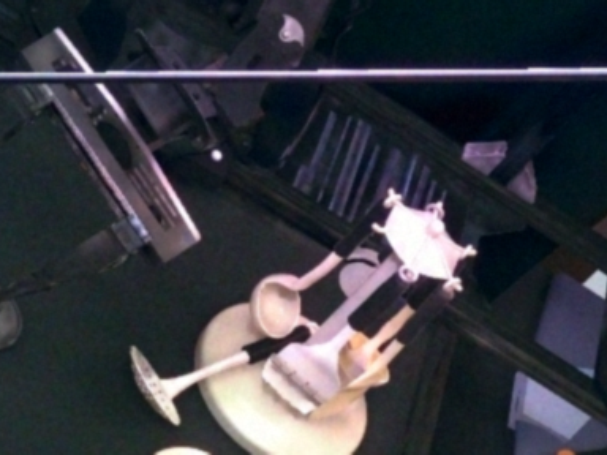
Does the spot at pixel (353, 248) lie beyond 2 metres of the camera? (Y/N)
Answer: N
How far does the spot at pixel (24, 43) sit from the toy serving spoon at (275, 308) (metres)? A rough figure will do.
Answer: 0.3
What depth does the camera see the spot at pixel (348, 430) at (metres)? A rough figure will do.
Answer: 1.6
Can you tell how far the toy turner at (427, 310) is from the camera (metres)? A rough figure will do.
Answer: 1.5
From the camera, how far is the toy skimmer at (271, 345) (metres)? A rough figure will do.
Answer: 1.6
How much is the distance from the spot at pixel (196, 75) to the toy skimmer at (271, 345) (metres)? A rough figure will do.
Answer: 1.2
